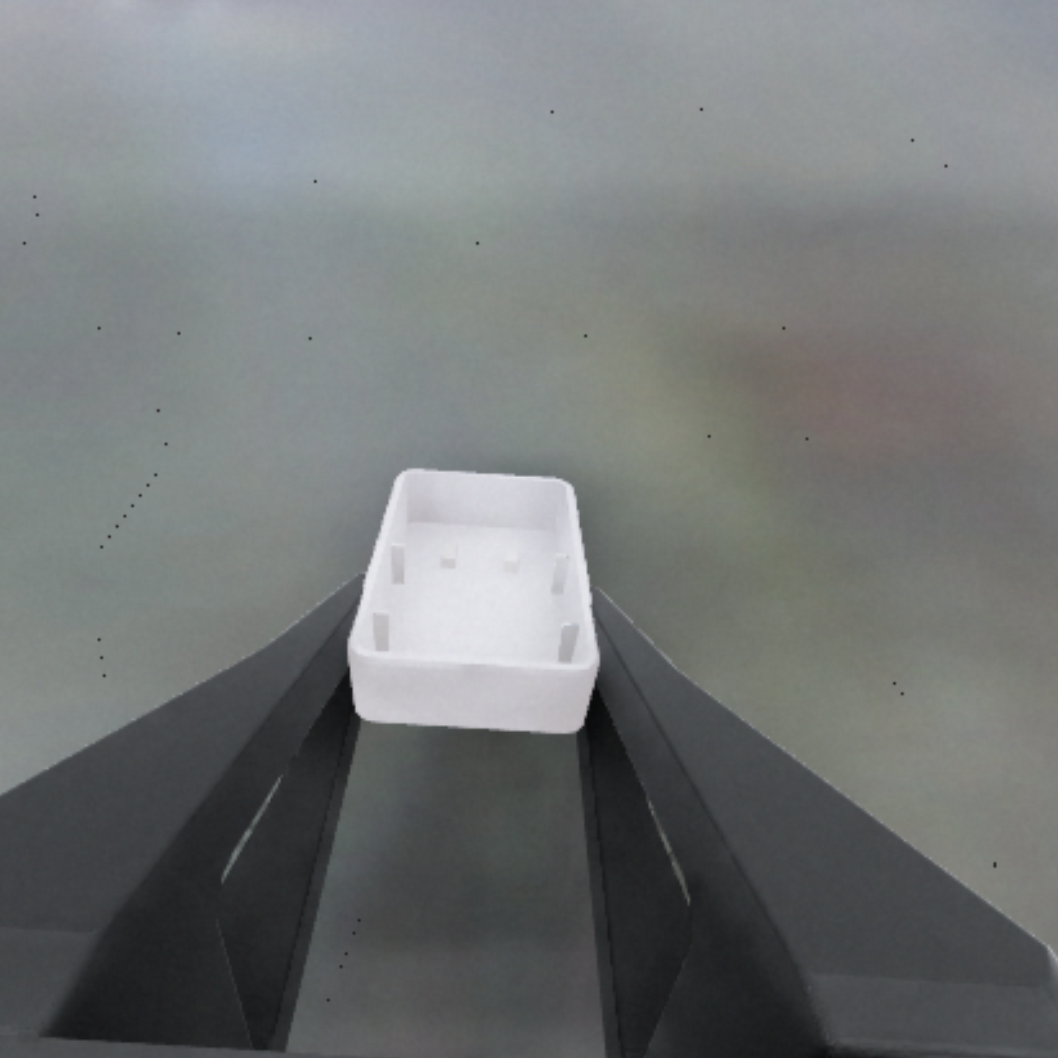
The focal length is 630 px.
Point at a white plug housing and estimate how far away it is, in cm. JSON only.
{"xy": [482, 583], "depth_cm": 12.5}
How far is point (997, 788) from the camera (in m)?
0.13
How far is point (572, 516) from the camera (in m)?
0.12
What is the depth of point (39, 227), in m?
0.21
